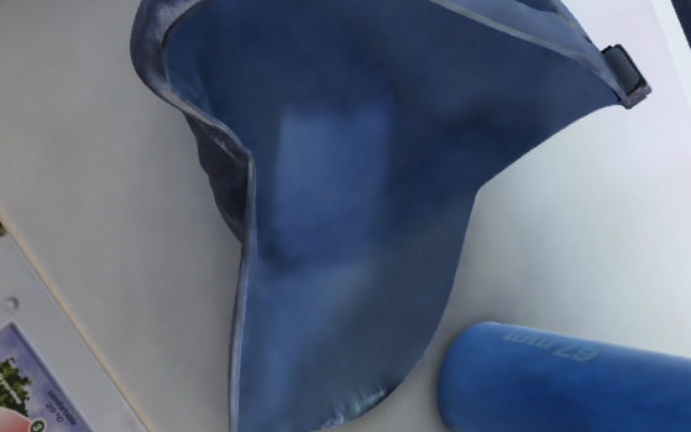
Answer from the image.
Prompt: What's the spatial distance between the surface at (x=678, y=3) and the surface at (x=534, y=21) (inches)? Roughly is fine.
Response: Estimated: 10in.

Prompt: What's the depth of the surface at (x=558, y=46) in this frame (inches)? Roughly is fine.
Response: It's about 7in away.

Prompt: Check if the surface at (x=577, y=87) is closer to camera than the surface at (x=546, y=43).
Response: No.

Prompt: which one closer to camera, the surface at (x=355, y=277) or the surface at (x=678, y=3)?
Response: The surface at (x=355, y=277) is closer to the camera.

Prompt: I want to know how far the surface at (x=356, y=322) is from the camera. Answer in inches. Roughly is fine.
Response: Approximately 12in.

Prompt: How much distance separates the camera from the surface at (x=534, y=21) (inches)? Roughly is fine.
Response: The depth is 7in.

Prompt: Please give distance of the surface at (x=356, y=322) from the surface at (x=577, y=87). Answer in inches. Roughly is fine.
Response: It's about 6in.

